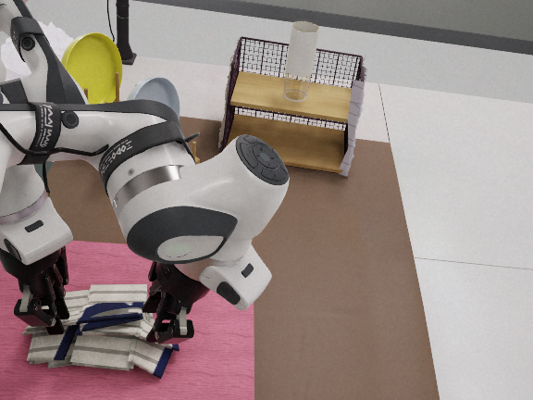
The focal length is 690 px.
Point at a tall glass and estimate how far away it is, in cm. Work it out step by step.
Position in the image: (303, 46)
Endpoints: (294, 101), (306, 20)
Size in the image = √((306 − 294)² + (101 − 20)²) = 82 px
Actual size ≈ 18.8 cm
Depth = focal length × actual size / size in the image = 690 × 18.8 / 82 = 158.2 cm
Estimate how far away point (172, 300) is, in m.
0.856
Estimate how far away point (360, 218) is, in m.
1.530
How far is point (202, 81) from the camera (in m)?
1.937
